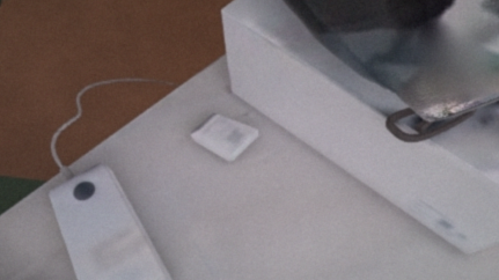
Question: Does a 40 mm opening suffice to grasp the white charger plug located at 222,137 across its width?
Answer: No.

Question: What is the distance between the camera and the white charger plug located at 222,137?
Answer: Around 385 mm.

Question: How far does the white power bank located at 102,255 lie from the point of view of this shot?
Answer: Around 315 mm.

